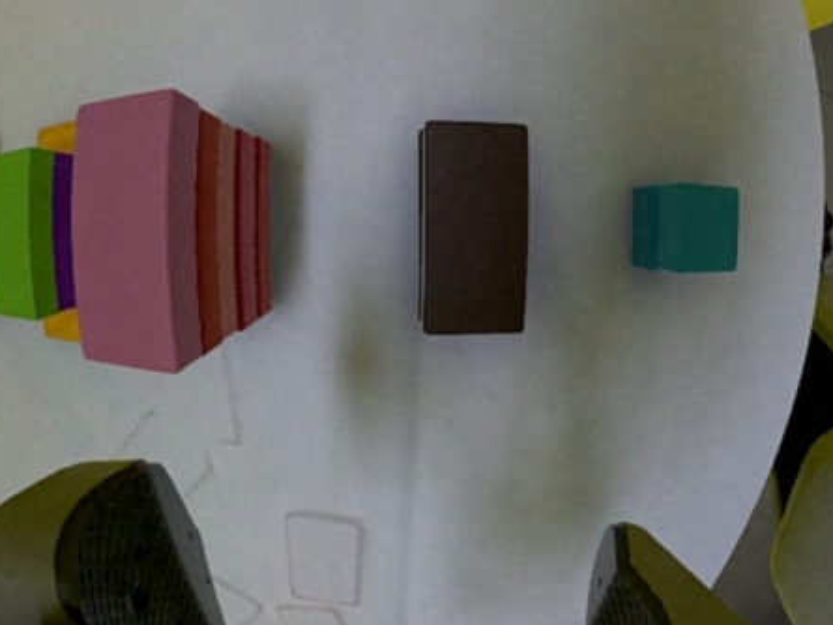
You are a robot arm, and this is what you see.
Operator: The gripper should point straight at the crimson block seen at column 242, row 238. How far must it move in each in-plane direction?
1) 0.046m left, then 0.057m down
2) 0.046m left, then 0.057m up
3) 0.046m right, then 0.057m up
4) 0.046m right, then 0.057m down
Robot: 2
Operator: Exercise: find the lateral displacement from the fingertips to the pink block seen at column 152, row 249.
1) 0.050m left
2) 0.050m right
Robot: 1
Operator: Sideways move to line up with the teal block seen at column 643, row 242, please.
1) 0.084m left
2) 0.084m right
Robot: 2
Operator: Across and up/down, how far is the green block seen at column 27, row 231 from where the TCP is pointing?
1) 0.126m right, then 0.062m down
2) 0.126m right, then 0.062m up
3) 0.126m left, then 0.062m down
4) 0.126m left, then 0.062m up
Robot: 4
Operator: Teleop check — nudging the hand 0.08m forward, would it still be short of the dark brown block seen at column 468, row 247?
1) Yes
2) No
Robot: 2
